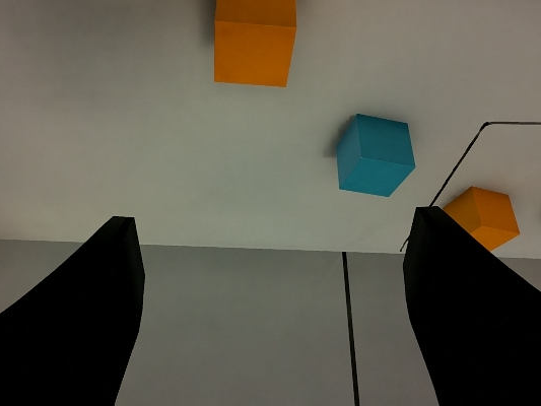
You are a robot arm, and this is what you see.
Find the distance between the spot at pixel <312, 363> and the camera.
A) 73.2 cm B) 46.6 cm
B)
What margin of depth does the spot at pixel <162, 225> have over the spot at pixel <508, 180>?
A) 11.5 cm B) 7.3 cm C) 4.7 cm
B)
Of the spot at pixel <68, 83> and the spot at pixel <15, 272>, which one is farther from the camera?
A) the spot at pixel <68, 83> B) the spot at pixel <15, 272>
B)
